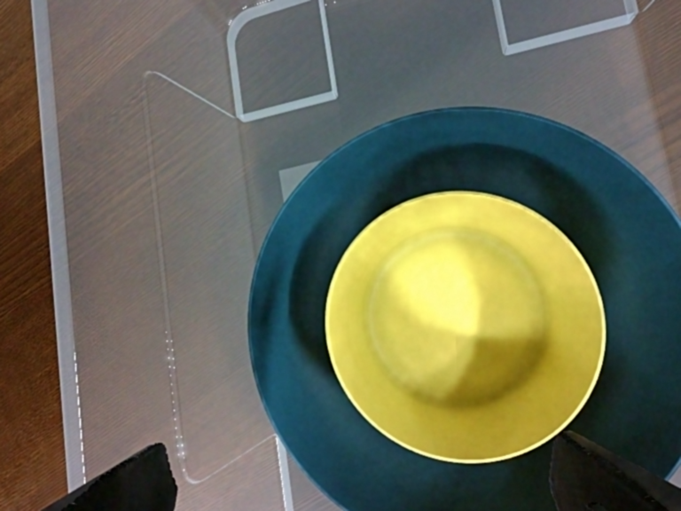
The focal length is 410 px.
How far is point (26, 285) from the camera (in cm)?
31.4
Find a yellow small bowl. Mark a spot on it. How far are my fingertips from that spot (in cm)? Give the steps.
Where the fingertips would meet: pixel (359, 461), depth ≈ 9.1 cm
Yellow small bowl: pixel (492, 335), depth ≈ 21.8 cm
Forward = object depth − fingertip depth = 21.8 − 9.1 = 12.7 cm
Right of the fingertips ≈ 7.7 cm
Down from the fingertips ≈ -0.3 cm
Total distance = √(forward² + right² + down²) = √(12.7² + 7.7² + (-0.3)²) = 14.9 cm
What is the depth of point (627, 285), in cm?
19.8
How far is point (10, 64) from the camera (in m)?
0.33
